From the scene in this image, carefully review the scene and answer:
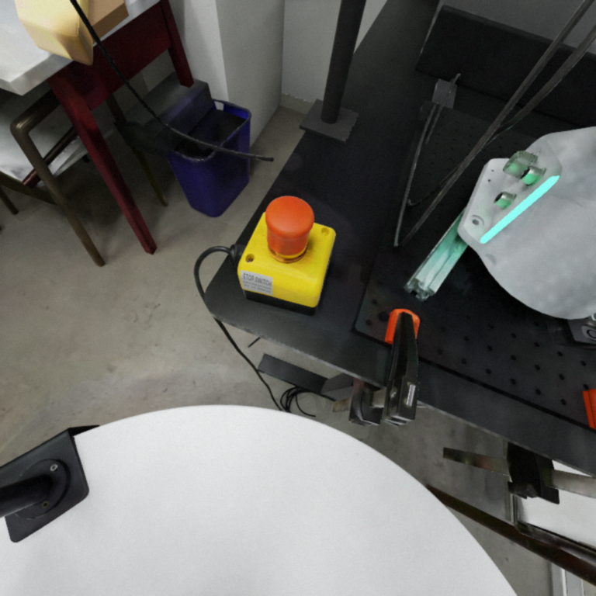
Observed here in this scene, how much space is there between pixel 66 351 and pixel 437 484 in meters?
1.557

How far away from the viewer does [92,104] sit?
0.736 metres

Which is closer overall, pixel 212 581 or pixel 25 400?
pixel 212 581

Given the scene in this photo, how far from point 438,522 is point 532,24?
801 millimetres

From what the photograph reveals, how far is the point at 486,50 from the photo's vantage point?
0.436m

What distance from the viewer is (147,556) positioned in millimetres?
280

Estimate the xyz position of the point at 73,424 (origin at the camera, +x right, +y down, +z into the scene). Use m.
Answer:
(-0.820, 0.460, 0.900)

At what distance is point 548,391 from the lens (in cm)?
24.3

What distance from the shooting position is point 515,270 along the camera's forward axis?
239 millimetres

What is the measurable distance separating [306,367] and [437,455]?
63.0 cm

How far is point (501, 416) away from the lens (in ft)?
0.790

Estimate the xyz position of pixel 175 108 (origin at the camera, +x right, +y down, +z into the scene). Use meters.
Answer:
(-0.498, -0.774, 1.006)

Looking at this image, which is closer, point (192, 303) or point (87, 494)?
point (87, 494)

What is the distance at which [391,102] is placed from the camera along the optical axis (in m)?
0.440

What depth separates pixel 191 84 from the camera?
1.070m

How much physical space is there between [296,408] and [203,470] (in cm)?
73.6
